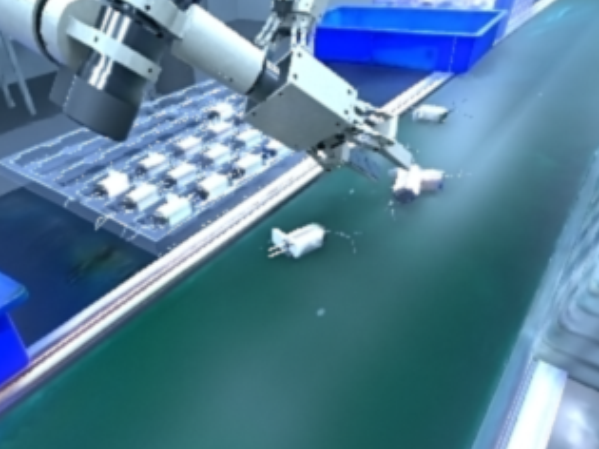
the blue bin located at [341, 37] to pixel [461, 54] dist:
26.7 cm
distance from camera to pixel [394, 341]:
37.2 cm
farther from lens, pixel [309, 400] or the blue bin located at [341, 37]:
The blue bin located at [341, 37]
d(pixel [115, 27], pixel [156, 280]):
22.4 cm
